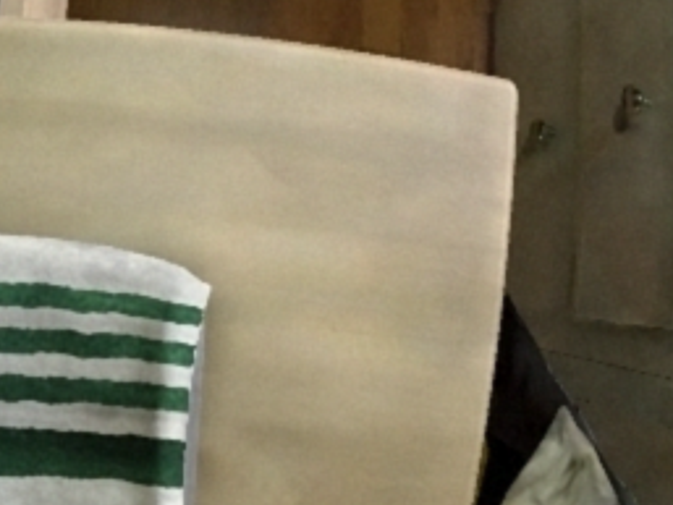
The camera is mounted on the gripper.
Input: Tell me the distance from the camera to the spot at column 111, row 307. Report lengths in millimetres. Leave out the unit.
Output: 171
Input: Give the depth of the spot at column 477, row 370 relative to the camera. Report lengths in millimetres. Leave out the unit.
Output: 198
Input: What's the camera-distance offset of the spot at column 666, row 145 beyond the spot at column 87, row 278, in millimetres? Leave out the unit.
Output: 582
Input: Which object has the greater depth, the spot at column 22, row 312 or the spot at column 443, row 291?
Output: spot at column 443, row 291
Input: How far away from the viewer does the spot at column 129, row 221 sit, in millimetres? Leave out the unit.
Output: 179
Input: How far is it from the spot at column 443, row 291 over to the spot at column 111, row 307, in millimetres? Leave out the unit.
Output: 80
